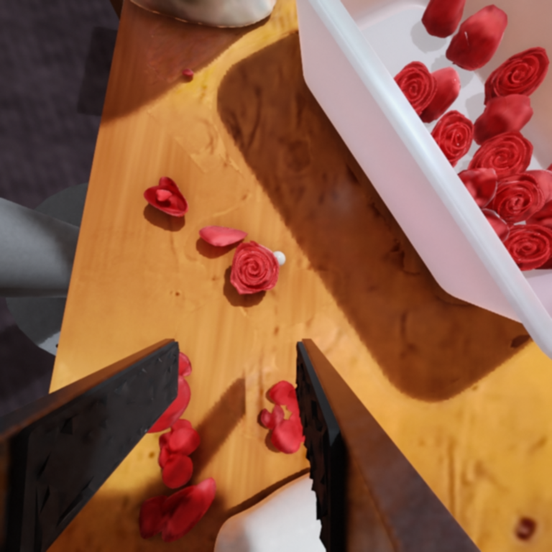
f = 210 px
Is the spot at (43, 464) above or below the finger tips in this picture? below
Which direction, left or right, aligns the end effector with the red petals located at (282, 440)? right
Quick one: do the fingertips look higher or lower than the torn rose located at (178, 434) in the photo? higher
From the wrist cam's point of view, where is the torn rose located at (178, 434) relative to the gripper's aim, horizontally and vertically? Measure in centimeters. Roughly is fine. 4 cm left, 6 cm down
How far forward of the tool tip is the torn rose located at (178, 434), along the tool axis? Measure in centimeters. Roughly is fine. roughly 5 cm
